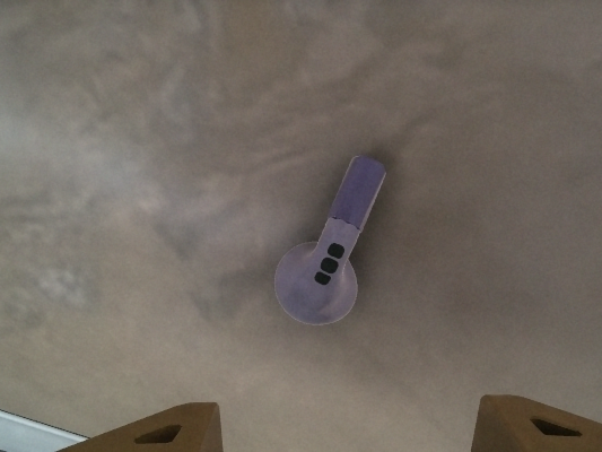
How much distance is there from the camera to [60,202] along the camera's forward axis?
0.427ft

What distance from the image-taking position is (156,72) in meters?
0.122

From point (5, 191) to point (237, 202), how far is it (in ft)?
0.144

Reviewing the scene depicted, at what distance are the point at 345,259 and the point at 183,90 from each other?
4.2cm

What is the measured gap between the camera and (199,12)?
0.388 ft

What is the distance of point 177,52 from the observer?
121 mm

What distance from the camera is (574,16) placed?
0.390ft

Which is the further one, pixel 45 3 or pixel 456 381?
pixel 456 381

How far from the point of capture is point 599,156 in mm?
128

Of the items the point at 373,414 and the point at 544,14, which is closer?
the point at 544,14

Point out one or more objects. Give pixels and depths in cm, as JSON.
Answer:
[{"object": "purple earbud", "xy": [322, 286], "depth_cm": 12.1}]

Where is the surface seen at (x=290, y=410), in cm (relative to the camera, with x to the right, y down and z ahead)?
(-0.2, 4.0, 14.7)

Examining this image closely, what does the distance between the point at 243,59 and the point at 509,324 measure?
76 mm

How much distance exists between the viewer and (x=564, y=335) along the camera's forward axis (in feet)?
0.464

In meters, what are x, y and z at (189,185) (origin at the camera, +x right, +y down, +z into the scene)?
(-0.021, -0.008, 0.129)

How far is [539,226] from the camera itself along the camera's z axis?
133mm

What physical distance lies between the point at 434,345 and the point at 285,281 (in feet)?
0.125
